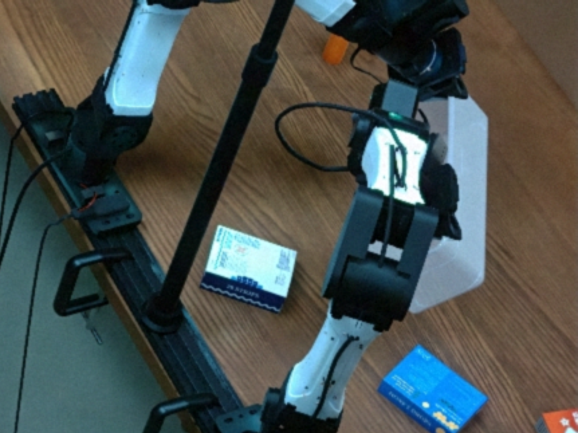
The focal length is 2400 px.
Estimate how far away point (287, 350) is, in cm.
300.6
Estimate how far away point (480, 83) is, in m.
3.38
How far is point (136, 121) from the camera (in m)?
2.95
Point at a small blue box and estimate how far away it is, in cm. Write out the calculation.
Pixel: (459, 400)
Edges: (396, 366), (467, 422)
Apparent span = √((467 - 396)² + (422 - 366)²) = 90 px
True span ≈ 11.3 cm
Distance from the camera = focal length · true span / apparent span = 2400 · 11.3 / 90 = 301.3 cm
